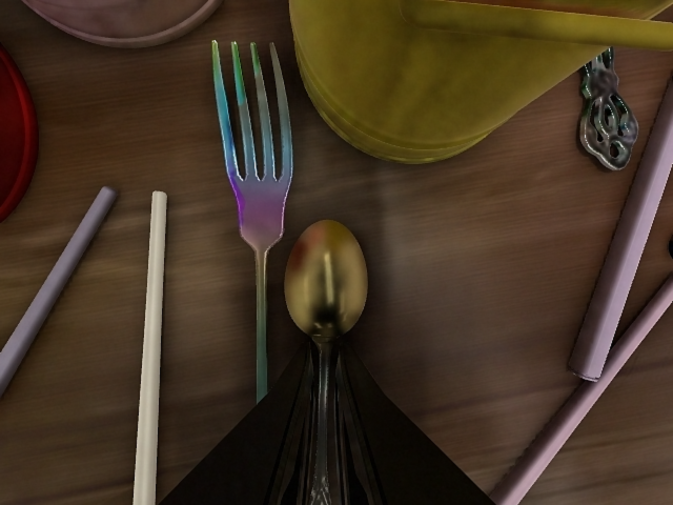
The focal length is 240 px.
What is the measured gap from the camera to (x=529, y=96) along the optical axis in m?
0.05

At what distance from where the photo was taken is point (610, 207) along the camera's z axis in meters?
0.10

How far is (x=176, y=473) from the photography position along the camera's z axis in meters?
0.10

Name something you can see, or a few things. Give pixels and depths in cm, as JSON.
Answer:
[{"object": "pink chopstick", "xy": [529, 473], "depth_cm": 9.9}, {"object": "lavender chopstick", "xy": [628, 230], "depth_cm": 9.3}, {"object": "cream white chopstick", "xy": [158, 222], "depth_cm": 8.5}, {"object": "rainbow fork", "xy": [272, 198], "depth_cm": 8.8}, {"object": "gold spoon", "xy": [323, 248], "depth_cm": 8.4}, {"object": "purple chopstick", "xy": [95, 219], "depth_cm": 8.4}]

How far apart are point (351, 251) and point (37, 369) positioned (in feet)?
0.43

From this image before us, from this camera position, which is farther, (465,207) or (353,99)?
(465,207)

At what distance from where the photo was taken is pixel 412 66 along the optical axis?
0.04m

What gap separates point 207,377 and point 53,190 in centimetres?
9.0

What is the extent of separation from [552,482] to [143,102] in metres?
0.23

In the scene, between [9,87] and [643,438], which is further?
[643,438]

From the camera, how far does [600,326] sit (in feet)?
0.31

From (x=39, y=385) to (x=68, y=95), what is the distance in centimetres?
11.0

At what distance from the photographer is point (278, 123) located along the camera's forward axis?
88 millimetres

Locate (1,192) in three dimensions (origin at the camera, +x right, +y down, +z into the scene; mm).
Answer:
(-114, -21, 80)

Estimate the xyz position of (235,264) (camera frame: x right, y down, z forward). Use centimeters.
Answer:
(-3.9, 0.5, 9.2)

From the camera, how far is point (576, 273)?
0.324 ft

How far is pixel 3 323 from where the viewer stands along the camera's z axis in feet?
0.29
